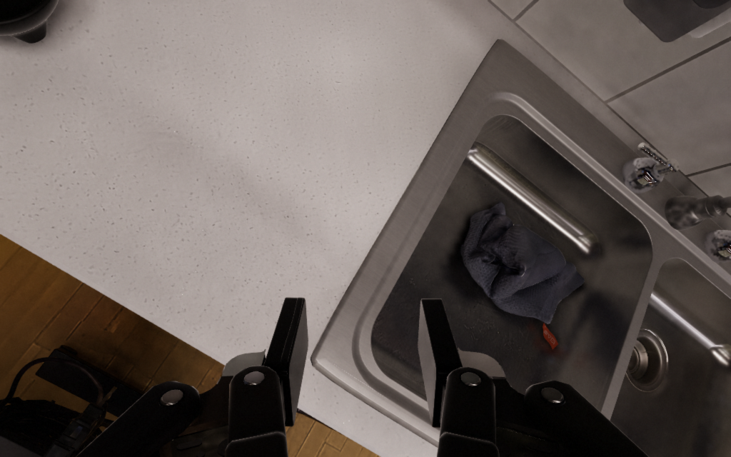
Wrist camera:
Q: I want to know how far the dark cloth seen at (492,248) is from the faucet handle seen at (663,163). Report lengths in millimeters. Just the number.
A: 275
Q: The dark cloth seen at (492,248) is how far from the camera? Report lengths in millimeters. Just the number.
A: 695
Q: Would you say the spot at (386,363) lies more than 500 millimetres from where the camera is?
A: yep
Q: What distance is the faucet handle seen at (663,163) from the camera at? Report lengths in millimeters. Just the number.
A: 643
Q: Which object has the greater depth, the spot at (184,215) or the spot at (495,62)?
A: spot at (495,62)
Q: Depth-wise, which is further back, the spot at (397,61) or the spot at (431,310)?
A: spot at (397,61)
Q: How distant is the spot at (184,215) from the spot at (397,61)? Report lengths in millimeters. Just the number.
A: 342
